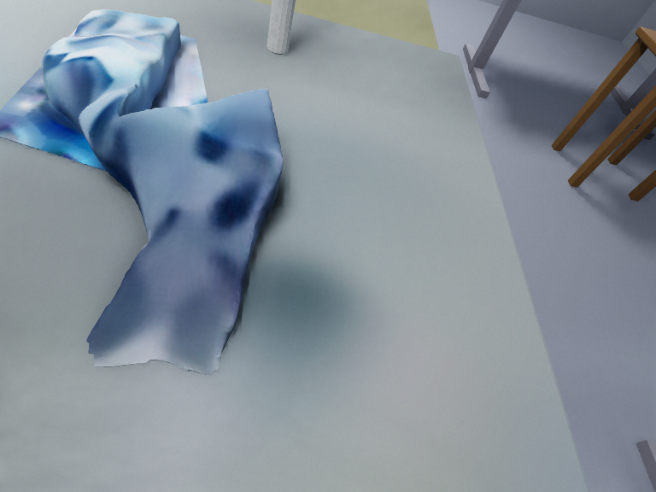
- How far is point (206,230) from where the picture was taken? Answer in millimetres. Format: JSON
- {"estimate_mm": 146}
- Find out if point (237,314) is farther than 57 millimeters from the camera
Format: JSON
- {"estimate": true}
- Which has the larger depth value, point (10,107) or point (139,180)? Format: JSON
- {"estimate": "point (10,107)"}
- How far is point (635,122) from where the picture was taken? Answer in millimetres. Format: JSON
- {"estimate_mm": 1324}
